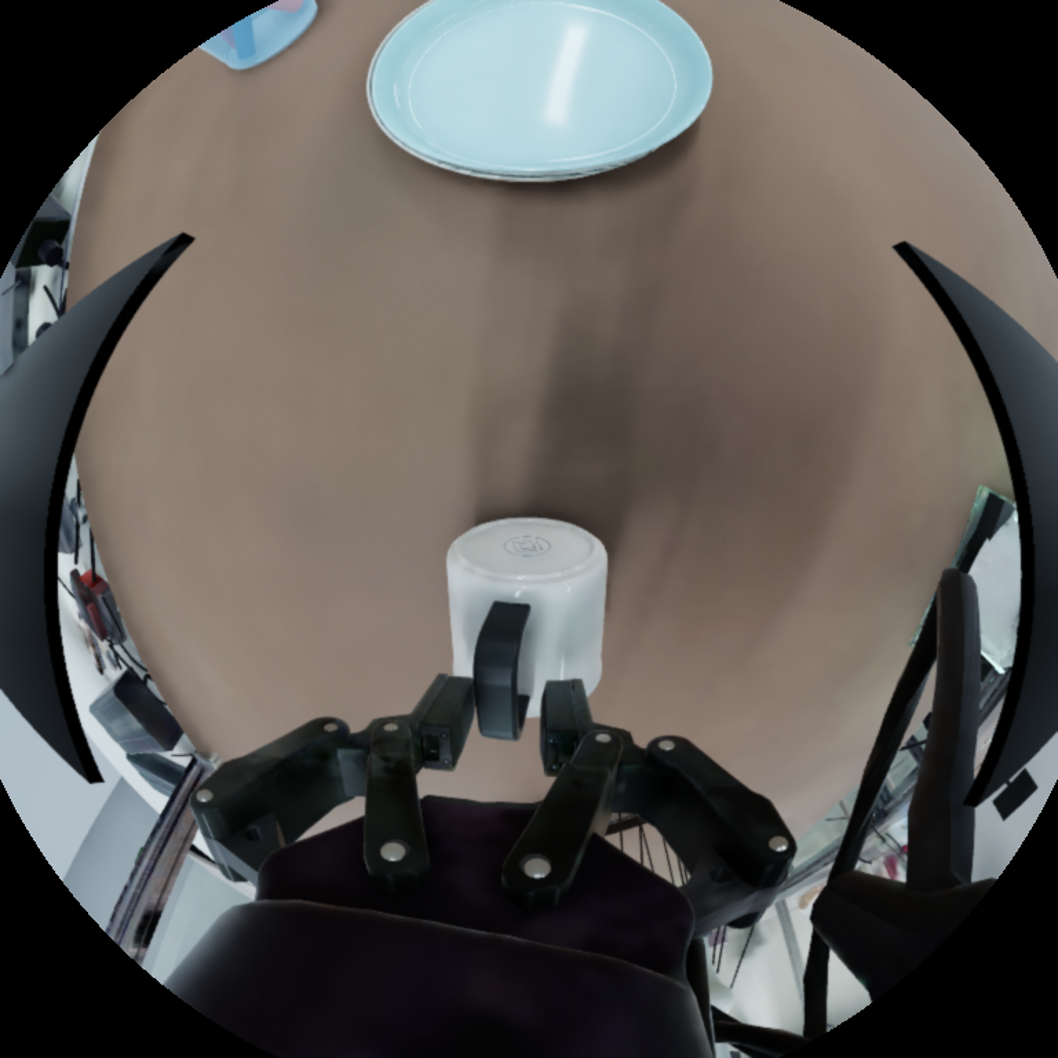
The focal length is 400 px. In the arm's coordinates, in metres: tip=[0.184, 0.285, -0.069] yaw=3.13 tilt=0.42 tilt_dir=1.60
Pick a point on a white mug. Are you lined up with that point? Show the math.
White mug: at (515, 569)
Where the gripper would land: (511, 664)
Error right in the picture ≈ 0.003 m
Error up in the picture ≈ 0.043 m
Picture right, in the arm's axes = (cos(yaw), sin(yaw)) = (cos(3.13), sin(3.13)) = (-1.000, 0.012)
Picture up, in the arm's axes = (-sin(yaw), cos(yaw)) = (-0.012, -1.000)
Move = error right * picture right + error up * picture up = 0.003 * (-1.000, 0.012) + 0.043 * (-0.012, -1.000) = (-0.004, -0.043) m
Goal = tip + move = (0.184, 0.285) + (-0.004, -0.043) = (0.180, 0.242) m
Distance to move = sqrt((-0.004)^2 + (-0.043)^2) = 0.043 m
Lined up (within 0.02 m)? 0.043 >= 0.02, so no
